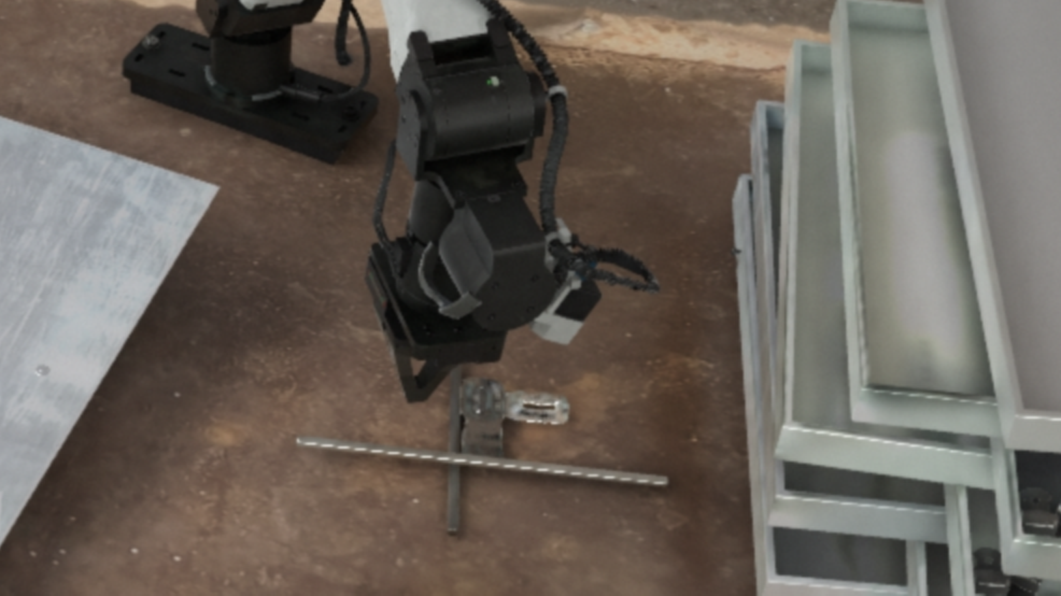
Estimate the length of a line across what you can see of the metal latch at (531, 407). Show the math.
True size ≈ 4.6 cm
Edge pixels: (504, 405), (569, 410)
Size in pixels = √((569 - 504)² + (410 - 405)²) = 65 px
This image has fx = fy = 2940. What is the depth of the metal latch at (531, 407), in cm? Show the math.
Depth = focal length · true size / size in pixels = 2940 · 4.6 / 65 = 208.1 cm
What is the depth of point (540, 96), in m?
1.842
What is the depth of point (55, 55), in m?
2.372
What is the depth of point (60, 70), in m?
2.357
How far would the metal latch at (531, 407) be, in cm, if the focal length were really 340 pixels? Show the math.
Depth = focal length · true size / size in pixels = 340 · 4.6 / 65 = 24.1 cm
